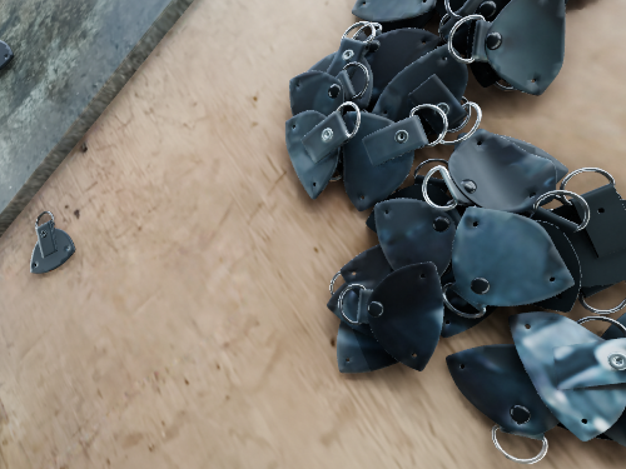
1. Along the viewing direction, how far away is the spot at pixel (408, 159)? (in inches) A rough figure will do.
8
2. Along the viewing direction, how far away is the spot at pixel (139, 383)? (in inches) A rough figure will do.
10
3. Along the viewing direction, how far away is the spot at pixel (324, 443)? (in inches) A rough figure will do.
8
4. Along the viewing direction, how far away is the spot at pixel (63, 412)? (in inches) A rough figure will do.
11
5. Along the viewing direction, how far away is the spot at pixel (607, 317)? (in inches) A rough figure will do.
7
